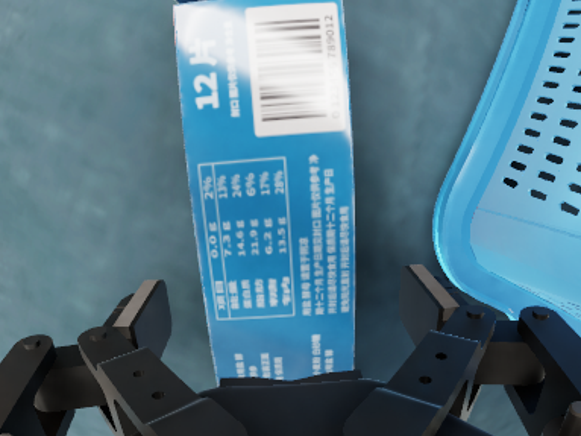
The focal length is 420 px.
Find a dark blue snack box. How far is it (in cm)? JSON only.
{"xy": [290, 88], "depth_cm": 11.1}
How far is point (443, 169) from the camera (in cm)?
16.6
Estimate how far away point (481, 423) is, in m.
0.198
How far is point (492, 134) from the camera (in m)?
0.158
